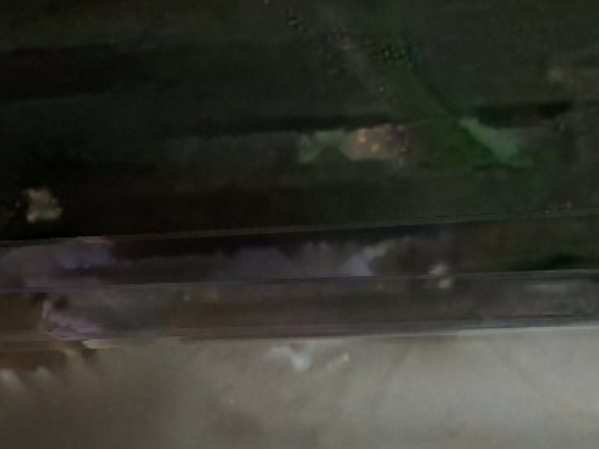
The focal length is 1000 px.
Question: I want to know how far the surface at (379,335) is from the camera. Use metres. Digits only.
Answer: 0.301

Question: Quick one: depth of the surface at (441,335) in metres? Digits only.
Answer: 0.301

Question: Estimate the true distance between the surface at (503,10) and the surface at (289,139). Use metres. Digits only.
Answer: 0.069

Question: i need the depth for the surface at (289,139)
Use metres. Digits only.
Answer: 0.272

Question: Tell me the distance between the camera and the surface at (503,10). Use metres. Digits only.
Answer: 0.271

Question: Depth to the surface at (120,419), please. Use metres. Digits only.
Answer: 0.311

